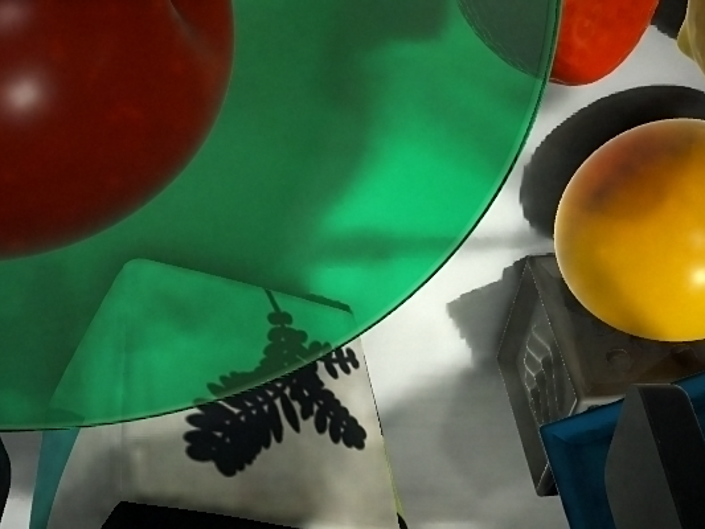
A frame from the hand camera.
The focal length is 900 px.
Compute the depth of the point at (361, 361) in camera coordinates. 26.9 cm
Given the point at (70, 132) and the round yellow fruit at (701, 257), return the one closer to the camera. The point at (70, 132)
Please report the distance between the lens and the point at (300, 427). 23.7 cm
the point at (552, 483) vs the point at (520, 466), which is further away The point at (520, 466)
